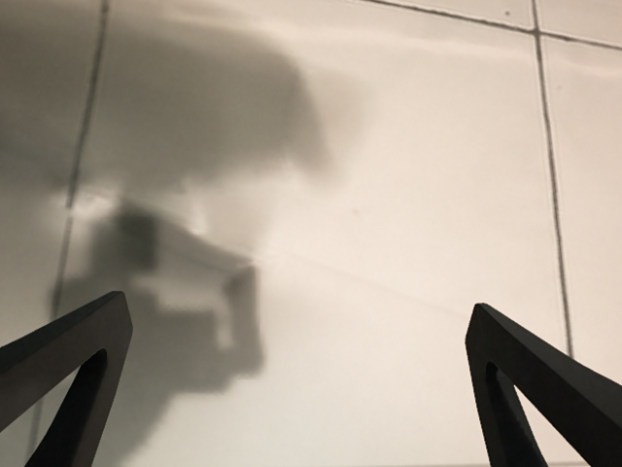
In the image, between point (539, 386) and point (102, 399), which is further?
point (102, 399)

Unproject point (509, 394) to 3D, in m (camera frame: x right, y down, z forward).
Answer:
(0.046, 0.037, 0.104)

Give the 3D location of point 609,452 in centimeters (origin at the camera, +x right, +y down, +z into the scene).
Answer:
(4.3, 3.2, 6.5)

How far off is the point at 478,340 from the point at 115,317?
0.293 feet

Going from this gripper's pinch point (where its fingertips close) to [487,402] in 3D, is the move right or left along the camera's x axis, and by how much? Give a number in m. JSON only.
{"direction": "right", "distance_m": 0.044}

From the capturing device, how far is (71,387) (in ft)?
0.340

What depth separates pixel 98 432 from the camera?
10.5cm

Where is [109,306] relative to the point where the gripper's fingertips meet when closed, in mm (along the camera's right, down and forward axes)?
(-45, -4, -12)

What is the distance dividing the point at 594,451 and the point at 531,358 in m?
0.020

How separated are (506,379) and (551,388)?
2.8 cm

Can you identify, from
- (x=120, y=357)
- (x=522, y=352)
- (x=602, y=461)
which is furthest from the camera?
(x=120, y=357)

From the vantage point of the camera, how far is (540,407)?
0.083m

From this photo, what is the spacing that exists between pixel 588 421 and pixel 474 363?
44 mm

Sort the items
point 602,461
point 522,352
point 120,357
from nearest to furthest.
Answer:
point 602,461
point 522,352
point 120,357

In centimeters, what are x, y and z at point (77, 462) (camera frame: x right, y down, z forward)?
(-5.0, 4.9, 9.7)

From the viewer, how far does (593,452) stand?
0.225 feet

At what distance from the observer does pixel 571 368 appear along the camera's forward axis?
80 millimetres

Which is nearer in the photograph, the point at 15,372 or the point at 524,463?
the point at 15,372

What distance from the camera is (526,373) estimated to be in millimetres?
88

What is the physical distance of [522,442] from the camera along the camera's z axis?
9.8 cm

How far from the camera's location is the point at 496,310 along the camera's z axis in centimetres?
10.8

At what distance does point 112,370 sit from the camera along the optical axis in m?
0.110

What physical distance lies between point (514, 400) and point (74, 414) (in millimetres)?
99

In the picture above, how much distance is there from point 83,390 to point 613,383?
107 millimetres

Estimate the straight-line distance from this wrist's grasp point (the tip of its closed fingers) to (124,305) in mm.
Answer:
45

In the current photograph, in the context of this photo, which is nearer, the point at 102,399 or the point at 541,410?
the point at 541,410
